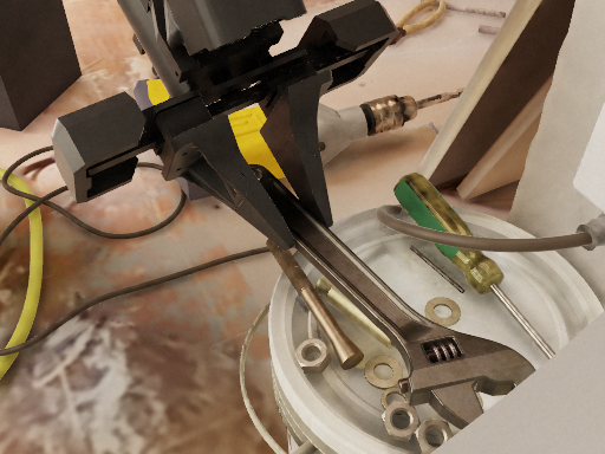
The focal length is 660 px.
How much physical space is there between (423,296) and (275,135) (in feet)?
0.40

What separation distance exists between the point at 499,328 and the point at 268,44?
0.19 m

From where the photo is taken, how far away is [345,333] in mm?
351

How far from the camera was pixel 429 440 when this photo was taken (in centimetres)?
30.9

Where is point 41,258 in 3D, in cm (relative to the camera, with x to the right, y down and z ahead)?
(-26.1, 3.1, 66.3)

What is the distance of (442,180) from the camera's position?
2.460 feet

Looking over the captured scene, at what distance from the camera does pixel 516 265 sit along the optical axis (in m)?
0.39

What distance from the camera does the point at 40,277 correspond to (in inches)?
25.36

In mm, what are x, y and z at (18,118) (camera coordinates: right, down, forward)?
(-351, -133, 816)

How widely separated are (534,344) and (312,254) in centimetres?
12.7

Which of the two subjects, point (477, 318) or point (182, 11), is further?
point (477, 318)

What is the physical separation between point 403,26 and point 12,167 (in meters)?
0.59

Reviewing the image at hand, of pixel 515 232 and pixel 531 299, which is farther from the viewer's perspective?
pixel 515 232

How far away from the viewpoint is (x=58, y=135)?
0.29 m

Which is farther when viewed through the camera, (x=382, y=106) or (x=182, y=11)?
(x=382, y=106)

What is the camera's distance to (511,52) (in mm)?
555

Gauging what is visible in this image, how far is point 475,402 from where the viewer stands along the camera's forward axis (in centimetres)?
26.7
